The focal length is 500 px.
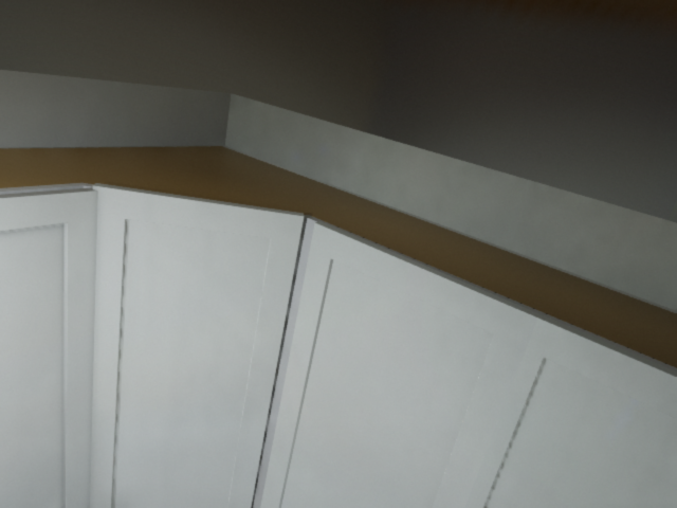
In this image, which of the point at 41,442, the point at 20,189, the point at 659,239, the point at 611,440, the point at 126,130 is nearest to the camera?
the point at 611,440

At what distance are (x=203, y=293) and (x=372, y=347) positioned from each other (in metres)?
0.373

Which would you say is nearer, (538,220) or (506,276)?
(506,276)

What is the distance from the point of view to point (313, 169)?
1.364 metres

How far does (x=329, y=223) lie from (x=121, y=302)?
17.96 inches

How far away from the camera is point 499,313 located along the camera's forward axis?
802 mm

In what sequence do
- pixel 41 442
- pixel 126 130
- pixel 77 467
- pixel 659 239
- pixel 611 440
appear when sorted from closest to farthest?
pixel 611 440 → pixel 659 239 → pixel 41 442 → pixel 77 467 → pixel 126 130

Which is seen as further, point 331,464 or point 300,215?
point 331,464

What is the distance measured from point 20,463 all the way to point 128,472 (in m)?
0.251

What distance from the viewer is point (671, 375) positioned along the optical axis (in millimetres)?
676

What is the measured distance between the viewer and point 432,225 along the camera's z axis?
1.144 m

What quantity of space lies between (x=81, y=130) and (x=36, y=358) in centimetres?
54.0

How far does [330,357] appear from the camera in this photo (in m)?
1.045

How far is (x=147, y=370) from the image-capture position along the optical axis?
1099 millimetres

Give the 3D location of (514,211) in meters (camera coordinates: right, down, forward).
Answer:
(0.378, -0.092, 1.067)

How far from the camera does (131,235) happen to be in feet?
3.212

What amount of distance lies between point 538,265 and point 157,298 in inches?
31.29

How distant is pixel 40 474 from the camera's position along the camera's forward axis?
3.505 ft

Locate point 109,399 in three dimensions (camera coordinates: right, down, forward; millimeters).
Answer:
(-507, 322, 1100)

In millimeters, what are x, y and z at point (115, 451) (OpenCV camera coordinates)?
(-524, 464, 1169)

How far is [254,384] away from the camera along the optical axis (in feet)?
3.746

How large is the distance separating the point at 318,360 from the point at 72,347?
50.1cm
